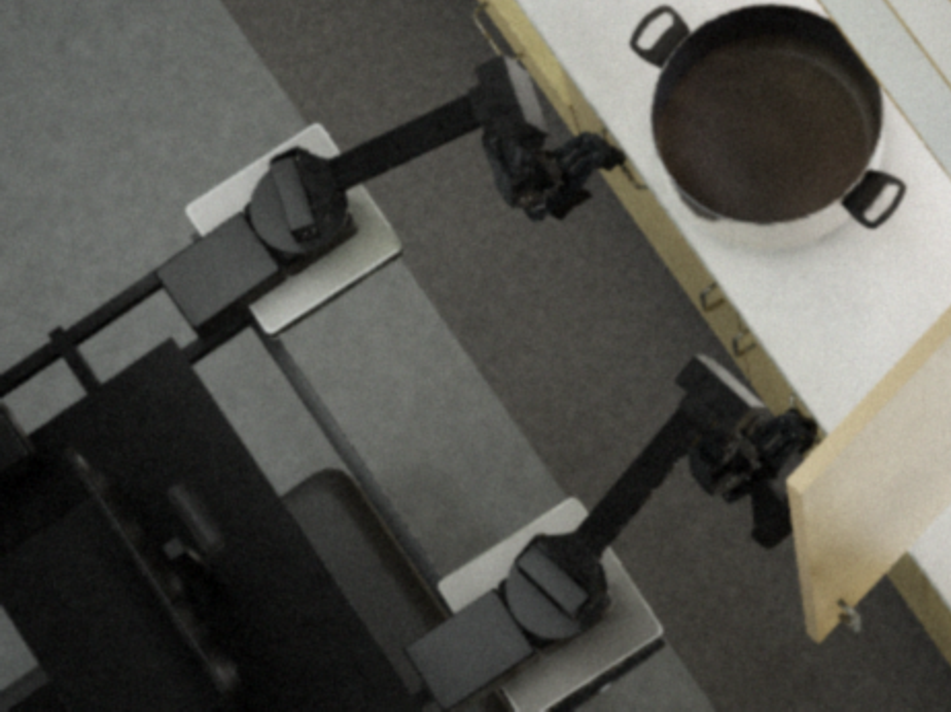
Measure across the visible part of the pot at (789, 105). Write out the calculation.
Real size ≈ 31.8 cm
Edge pixels: (741, 6), (798, 244)
Apparent size = √((798 − 741)² + (244 − 6)²) = 245 px
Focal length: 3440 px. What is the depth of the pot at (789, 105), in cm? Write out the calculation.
Depth = focal length × real size ÷ apparent size = 3440 × 31.8 ÷ 245 = 446.5 cm
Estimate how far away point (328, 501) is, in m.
5.125
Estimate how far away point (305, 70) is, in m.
5.528
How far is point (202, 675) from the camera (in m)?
4.237
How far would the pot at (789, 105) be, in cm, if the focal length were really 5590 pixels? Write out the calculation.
Depth = focal length × real size ÷ apparent size = 5590 × 31.8 ÷ 245 = 725.6 cm
